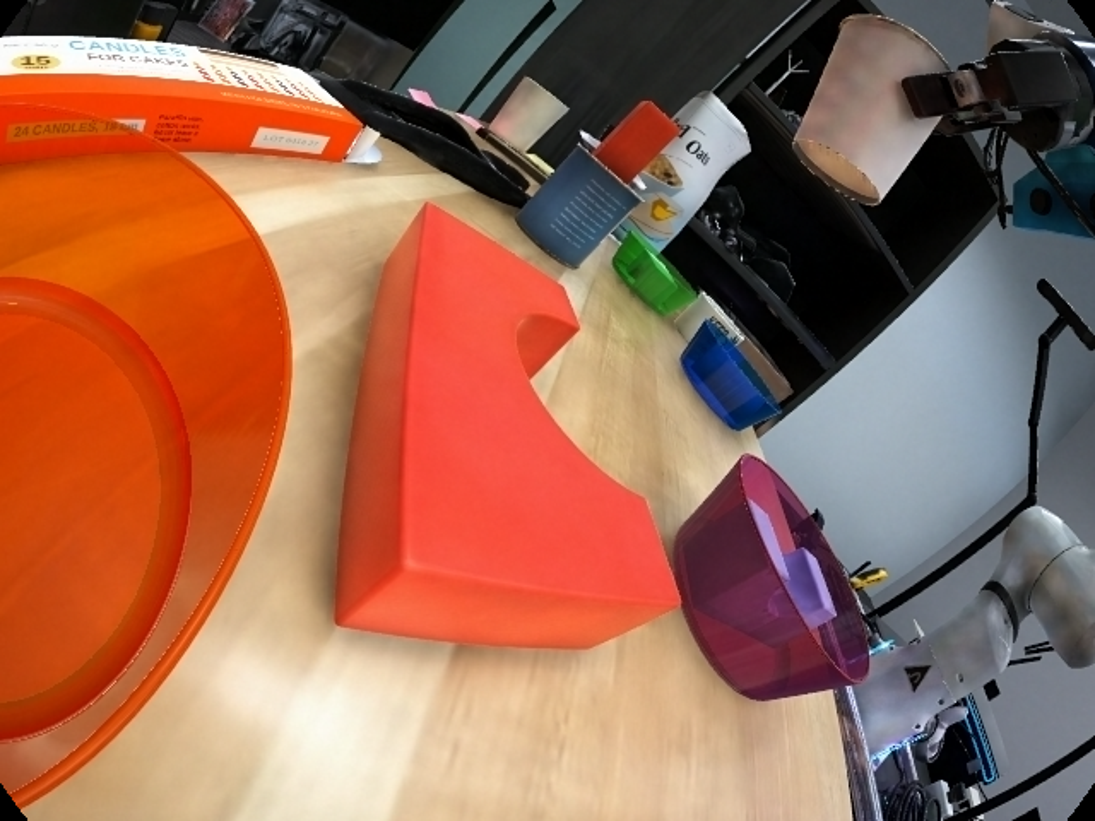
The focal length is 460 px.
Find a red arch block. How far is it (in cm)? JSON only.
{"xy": [510, 548], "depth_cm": 8.0}
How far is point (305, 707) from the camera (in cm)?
6.4
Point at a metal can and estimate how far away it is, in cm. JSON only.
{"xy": [592, 211], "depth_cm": 34.1}
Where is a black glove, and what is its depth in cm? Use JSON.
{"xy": [365, 105], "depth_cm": 29.2}
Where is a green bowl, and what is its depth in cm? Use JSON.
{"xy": [633, 264], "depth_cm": 49.0}
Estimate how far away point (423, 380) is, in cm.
9.4
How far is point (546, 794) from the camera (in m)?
0.08
